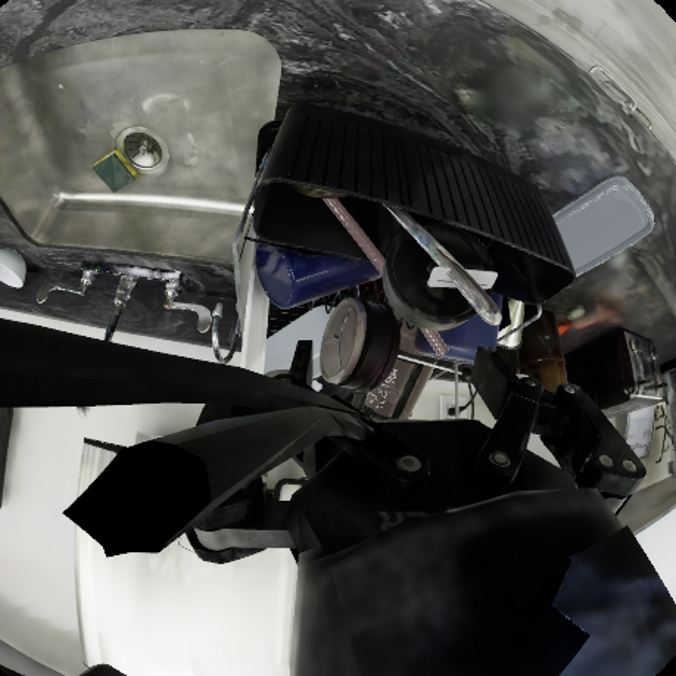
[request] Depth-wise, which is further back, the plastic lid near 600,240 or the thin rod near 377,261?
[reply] It would be the plastic lid.
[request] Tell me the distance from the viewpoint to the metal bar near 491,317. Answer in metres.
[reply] Looks like 0.171 m.
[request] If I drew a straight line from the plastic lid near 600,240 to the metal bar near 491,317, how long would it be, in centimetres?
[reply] About 39.0 cm, straight-line.
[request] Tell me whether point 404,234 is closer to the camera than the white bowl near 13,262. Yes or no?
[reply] yes
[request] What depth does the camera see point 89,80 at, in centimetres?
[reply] Close to 27.6 cm.
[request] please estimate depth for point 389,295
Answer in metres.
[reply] It's 0.213 m away.
